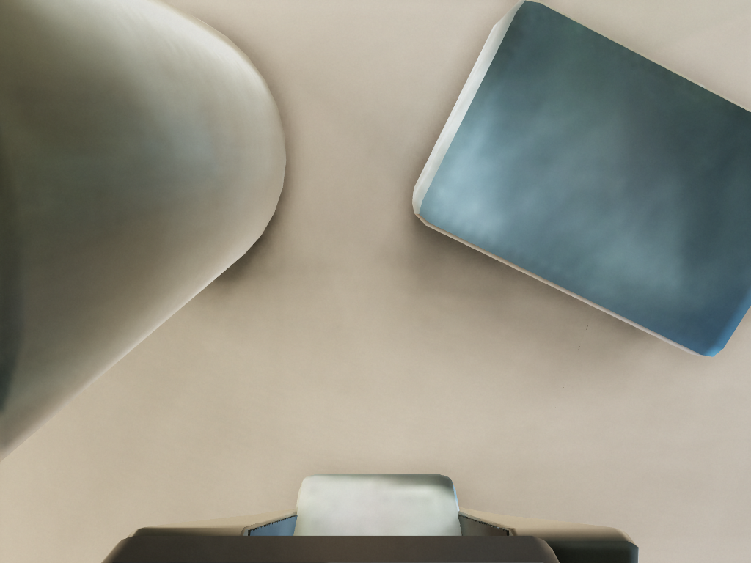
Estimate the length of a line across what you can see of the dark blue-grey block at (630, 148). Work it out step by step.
True size: about 5.4 cm
Edges: (560, 290), (670, 68)
Size in the image = sqrt((670 - 560)^2 + (290 - 68)^2) = 248 px
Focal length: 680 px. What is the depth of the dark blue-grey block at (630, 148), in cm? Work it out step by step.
Distance from the camera = focal length * true size / size in the image = 680 * 5.4 / 248 = 14.8 cm
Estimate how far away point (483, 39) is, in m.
0.18
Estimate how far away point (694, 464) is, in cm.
20.1
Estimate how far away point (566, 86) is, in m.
0.15
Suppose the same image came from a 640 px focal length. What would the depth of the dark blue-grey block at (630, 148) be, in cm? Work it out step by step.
Distance from the camera = focal length * true size / size in the image = 640 * 5.4 / 248 = 13.9 cm
